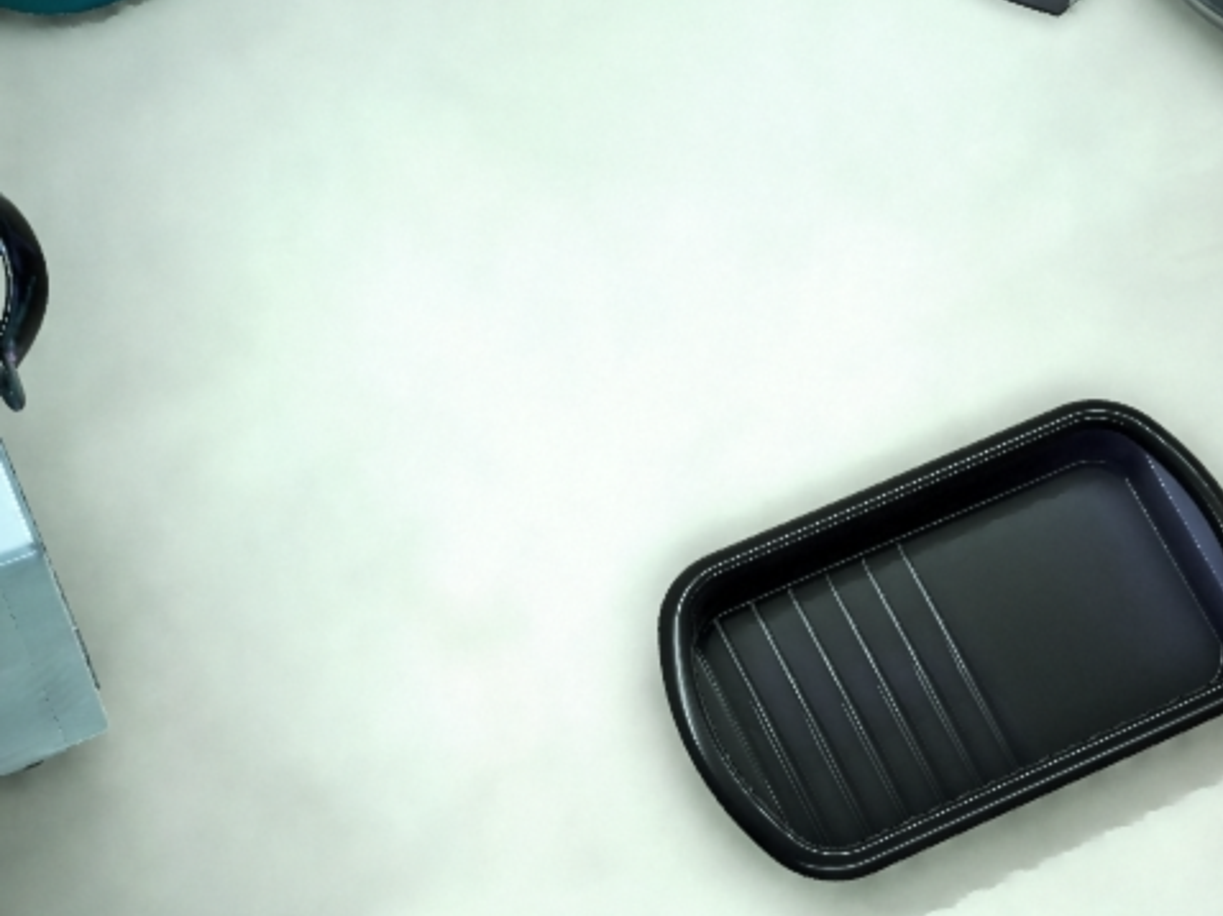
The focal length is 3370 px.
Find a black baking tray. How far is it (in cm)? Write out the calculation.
Location: (1006, 669)
Endpoints: (897, 476), (1036, 800)
Apparent span = √((1036 − 897)² + (800 − 476)²) = 353 px
Actual span ≈ 15.2 cm
Distance from the camera = focal length × actual span / apparent span = 3370 × 15.2 / 353 = 145.1 cm
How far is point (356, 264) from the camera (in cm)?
148.6
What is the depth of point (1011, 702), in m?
1.408
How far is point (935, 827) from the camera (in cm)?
135.1
